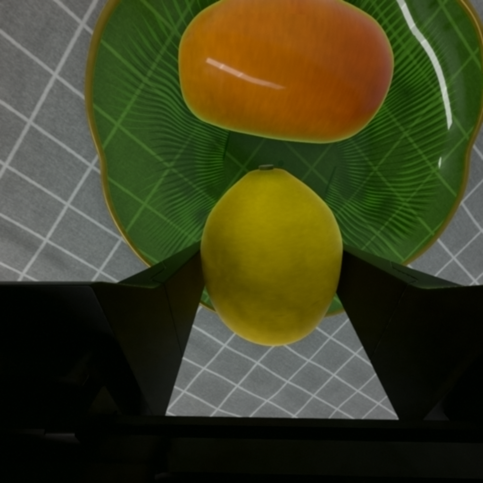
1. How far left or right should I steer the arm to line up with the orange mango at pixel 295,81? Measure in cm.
1.3 centimeters right
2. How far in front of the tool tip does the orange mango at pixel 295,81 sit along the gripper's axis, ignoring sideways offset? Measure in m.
0.016 meters
